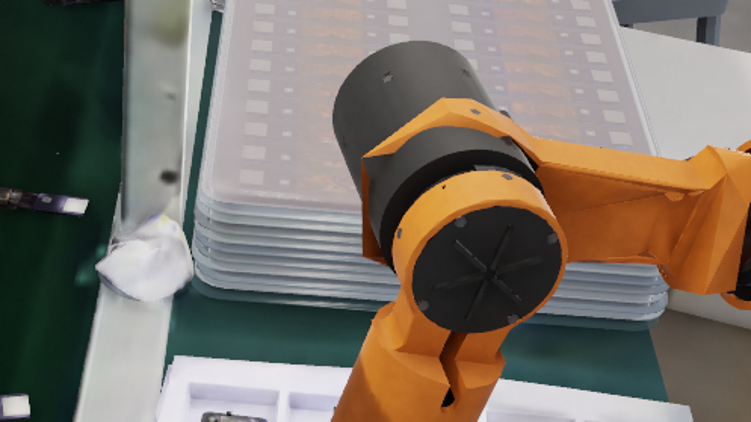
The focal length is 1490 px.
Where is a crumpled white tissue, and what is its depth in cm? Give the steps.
Pixel: (154, 271)
Edges: (105, 285), (185, 240)
Size in pixels = sqrt((185 - 105)^2 + (285 - 240)^2) = 92 px
Physical size: about 6.2 cm
Distance = focal length * physical size / size in pixels = 1490 * 6.2 / 92 = 100.4 cm
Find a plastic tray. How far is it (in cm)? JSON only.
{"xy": [342, 304], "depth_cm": 99.8}
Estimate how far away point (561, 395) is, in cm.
92.7
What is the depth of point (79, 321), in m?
0.97
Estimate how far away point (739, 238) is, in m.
0.49
